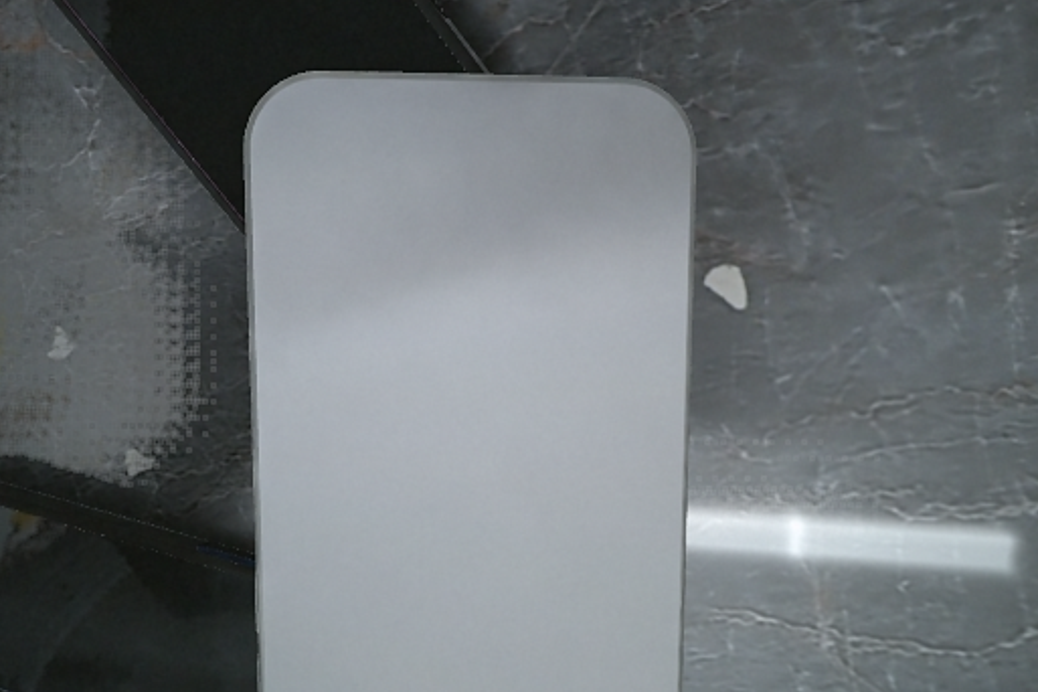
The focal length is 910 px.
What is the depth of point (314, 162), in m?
0.14
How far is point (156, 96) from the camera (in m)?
0.23
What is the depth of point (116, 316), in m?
0.26
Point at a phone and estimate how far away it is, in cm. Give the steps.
Pixel: (490, 272)
Opposite edges: (253, 451), (687, 451)
Apparent size = 687 - 253 = 434 px
Physical size ≈ 7.1 cm
Distance = focal length * physical size / apparent size = 910 * 7.1 / 434 = 14.9 cm
